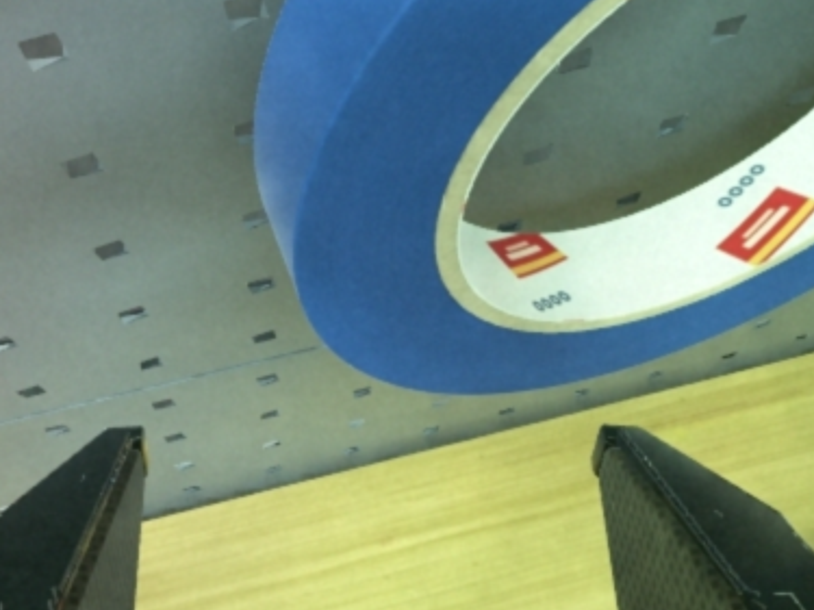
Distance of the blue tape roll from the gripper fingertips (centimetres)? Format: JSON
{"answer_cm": 3.6}
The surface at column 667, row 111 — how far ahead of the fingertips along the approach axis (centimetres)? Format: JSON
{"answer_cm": 8.4}
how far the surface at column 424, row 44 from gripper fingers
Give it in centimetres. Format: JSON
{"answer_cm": 3.7}
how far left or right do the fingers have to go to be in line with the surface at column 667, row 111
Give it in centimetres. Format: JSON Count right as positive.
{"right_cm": 5.4}
